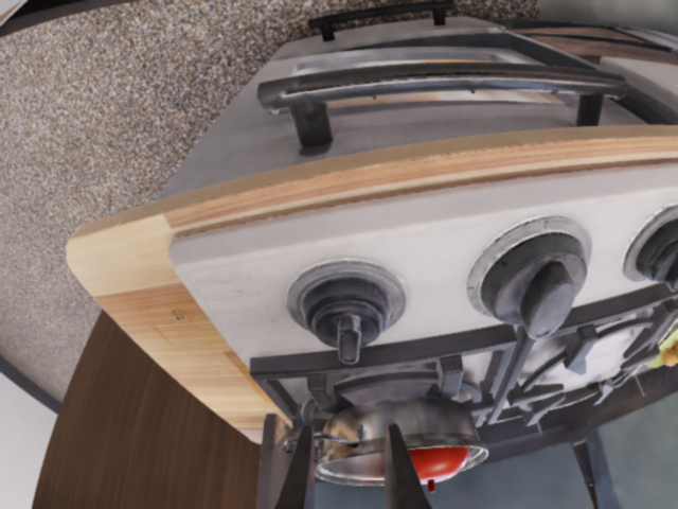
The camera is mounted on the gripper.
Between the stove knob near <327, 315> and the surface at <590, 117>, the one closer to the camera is the stove knob near <327, 315>.
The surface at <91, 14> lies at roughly 42.9 cm from the camera.
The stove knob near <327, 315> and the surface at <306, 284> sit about 1.5 cm from each other.
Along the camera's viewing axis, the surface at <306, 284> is 12.8 cm out.
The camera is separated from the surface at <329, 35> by 40.0 cm.
